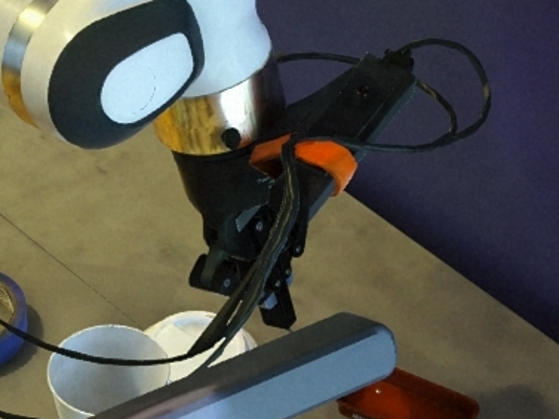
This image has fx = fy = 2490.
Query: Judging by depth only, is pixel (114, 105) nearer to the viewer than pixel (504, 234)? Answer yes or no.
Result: Yes.
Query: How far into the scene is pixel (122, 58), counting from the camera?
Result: 4.8 ft.
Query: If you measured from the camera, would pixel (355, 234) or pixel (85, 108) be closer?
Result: Pixel (85, 108).
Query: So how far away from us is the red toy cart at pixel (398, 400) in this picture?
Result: 6.0 ft.
